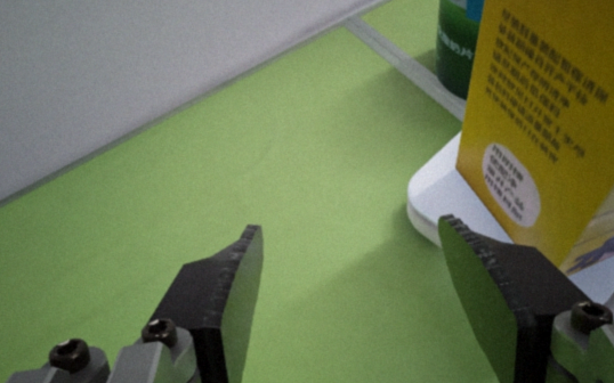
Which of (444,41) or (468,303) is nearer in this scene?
(468,303)

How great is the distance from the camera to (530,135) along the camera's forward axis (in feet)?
0.717

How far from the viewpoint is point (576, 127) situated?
0.613 feet

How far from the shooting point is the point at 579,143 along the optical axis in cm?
18.9

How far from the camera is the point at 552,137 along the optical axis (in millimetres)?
203

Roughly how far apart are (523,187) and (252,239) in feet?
0.586

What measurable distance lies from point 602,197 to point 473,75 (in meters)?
0.091

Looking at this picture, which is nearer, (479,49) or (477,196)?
(479,49)

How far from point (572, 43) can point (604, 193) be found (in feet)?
0.201

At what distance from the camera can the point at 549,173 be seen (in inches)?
8.51

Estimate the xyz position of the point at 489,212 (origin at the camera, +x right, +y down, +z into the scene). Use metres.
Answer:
(0.114, 0.013, 0.291)

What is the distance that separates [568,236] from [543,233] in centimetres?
2.0

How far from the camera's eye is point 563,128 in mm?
195

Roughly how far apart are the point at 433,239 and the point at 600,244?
10.0cm

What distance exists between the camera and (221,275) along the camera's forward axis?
0.306 feet

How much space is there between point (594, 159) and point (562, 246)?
0.202 ft

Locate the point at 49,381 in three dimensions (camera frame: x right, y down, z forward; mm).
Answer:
(-32, 24, 57)

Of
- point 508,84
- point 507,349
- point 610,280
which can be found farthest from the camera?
point 610,280

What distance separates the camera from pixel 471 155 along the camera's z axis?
283 mm

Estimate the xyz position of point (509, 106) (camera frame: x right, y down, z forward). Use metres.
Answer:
(0.098, -0.041, 0.225)

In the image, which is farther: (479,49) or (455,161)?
(455,161)

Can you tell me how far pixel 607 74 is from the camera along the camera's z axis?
0.532 ft

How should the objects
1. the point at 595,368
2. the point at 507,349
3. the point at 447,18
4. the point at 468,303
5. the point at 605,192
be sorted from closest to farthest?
1. the point at 595,368
2. the point at 507,349
3. the point at 468,303
4. the point at 605,192
5. the point at 447,18
